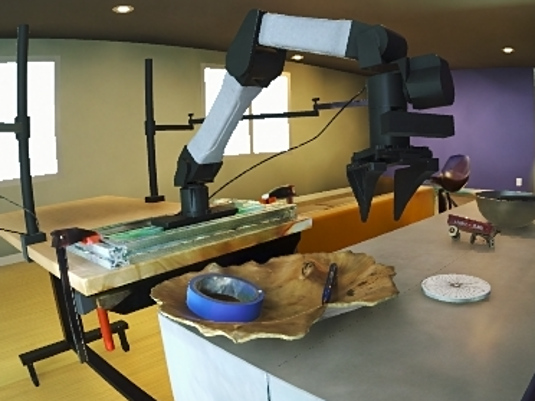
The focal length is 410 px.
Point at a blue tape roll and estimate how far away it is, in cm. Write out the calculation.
Pixel: (196, 286)
Endpoints: (187, 296), (262, 299)
Size in pixels = sqrt((262 - 187)^2 + (299 - 296)^2) = 75 px
Actual size ≈ 9.1 cm
Depth = focal length * actual size / size in pixels = 410 * 9.1 / 75 = 49.7 cm
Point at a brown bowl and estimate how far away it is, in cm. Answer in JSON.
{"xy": [285, 276], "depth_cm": 58.8}
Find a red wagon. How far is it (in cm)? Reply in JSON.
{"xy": [462, 223], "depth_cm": 81.6}
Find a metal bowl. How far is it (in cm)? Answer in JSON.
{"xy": [492, 209], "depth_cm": 93.4}
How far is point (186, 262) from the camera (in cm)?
76.3
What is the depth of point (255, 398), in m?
0.407
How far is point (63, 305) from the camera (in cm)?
158.1
